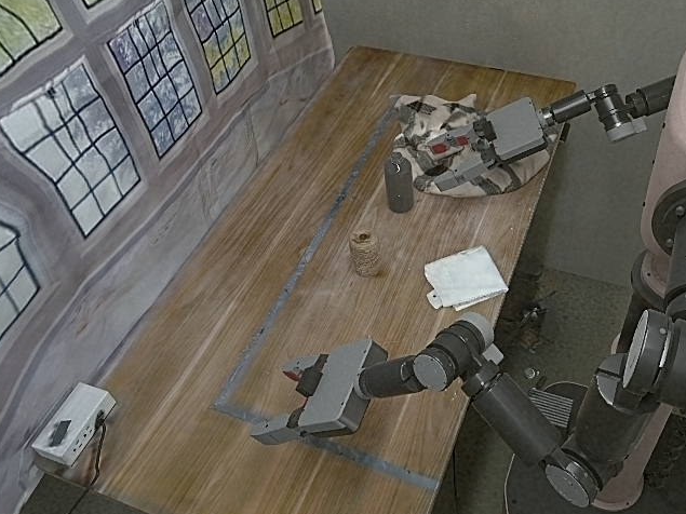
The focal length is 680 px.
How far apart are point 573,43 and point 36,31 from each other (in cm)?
137.0

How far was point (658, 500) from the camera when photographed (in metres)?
1.766

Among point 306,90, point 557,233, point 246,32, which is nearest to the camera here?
point 246,32

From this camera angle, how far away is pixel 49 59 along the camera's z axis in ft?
3.816

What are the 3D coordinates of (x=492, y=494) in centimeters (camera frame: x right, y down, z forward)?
(45.5, 71.3, 209.3)

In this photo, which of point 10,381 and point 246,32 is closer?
point 10,381

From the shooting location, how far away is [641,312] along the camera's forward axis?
3.968 feet

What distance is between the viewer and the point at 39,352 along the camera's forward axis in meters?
1.348

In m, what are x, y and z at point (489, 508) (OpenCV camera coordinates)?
(0.442, 0.745, 2.069)

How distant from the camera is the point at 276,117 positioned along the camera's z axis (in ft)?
6.143

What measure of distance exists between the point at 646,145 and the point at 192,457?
5.041 ft

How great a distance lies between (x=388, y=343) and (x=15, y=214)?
28.77 inches

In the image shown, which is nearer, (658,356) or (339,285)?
(658,356)

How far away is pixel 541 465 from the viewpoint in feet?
3.084

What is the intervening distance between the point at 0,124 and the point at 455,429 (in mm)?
939

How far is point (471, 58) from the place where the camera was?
2038 millimetres

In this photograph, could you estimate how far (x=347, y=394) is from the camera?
103.4 centimetres
